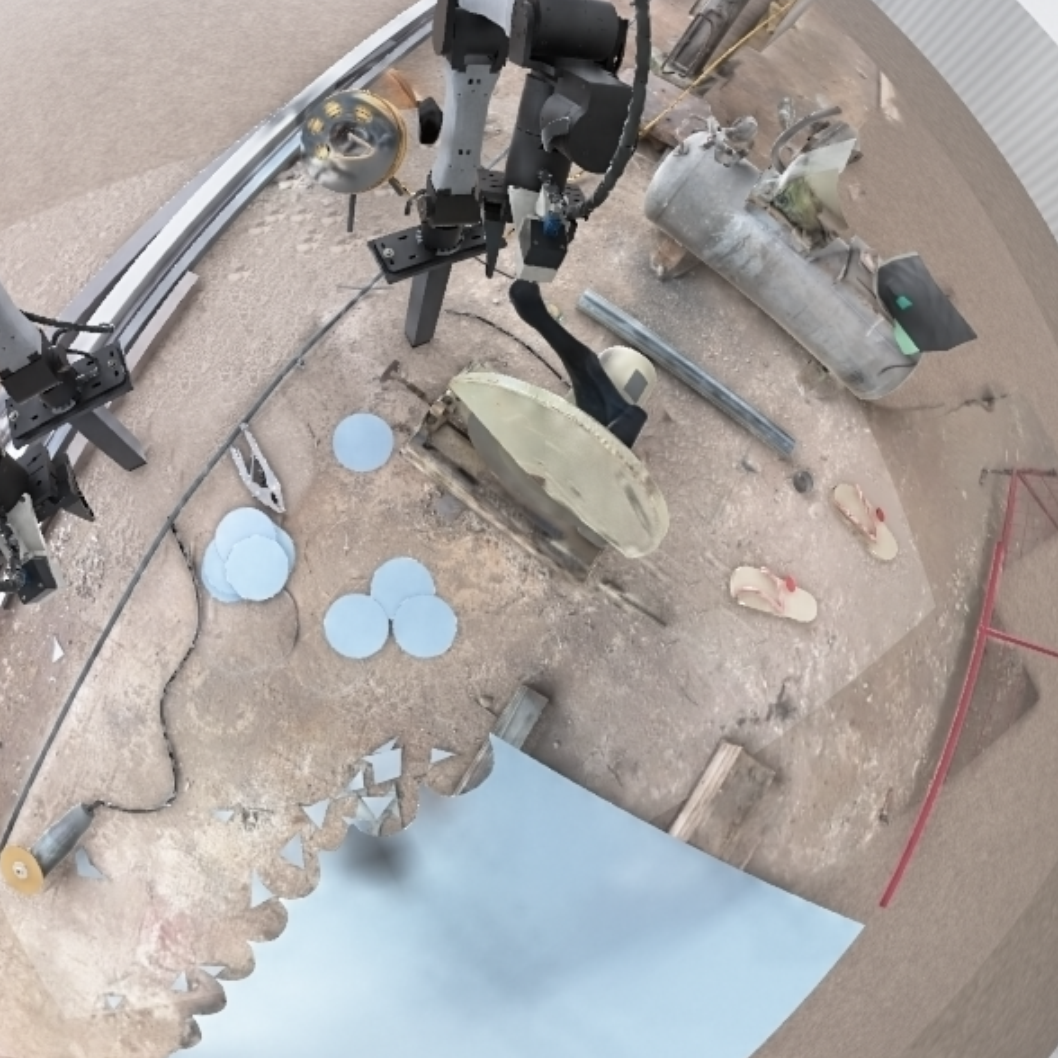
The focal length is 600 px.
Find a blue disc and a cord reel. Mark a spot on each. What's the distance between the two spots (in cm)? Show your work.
Blue disc: pixel (423, 625), depth ≈ 106.6 cm
Cord reel: pixel (373, 128), depth ≈ 105.4 cm
Offset in the image plane ≈ 99.9 cm
Depth offset = 106.6 − 105.4 = 1.2 cm
Straight-line distance = √(offset in the image plane² + depth offset²) = √(99.9² + 1.2²) = 99.9 cm
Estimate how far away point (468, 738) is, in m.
1.036
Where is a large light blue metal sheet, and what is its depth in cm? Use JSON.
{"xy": [448, 992], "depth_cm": 83.3}
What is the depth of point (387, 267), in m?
0.847
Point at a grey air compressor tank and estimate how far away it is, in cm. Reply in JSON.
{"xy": [826, 294], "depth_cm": 114.4}
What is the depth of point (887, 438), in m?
1.444
